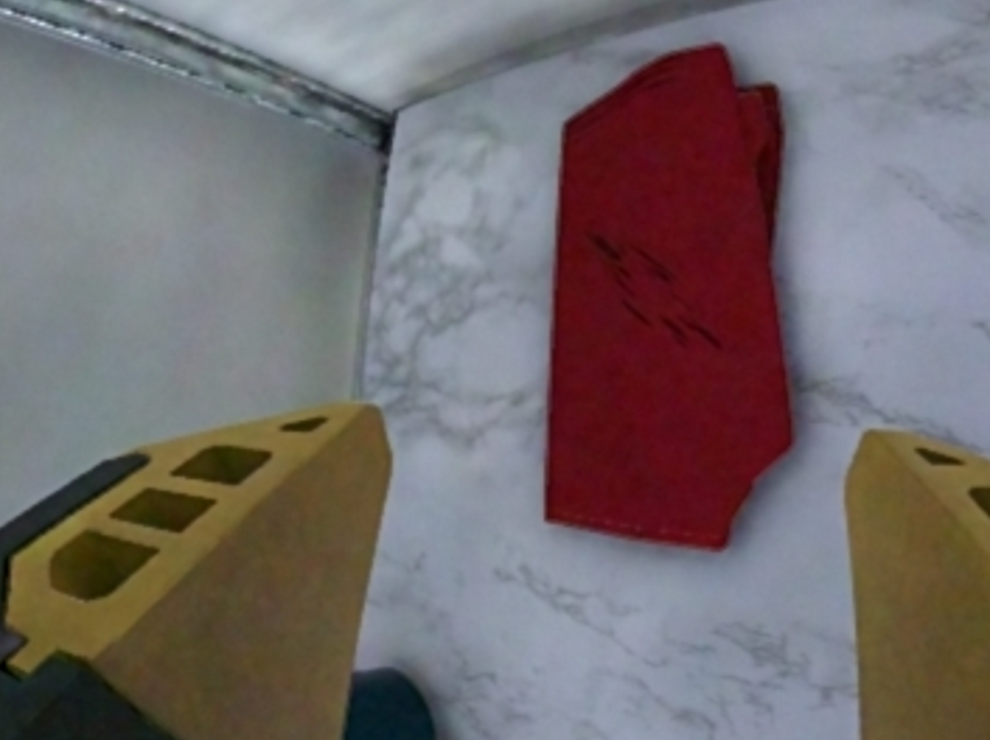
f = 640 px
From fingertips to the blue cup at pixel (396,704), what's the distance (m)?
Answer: 0.363 m
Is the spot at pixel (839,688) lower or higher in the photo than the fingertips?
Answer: lower
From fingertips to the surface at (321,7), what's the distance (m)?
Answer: 0.390 m
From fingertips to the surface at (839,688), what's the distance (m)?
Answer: 0.232 m
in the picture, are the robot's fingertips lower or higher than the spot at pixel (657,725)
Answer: higher
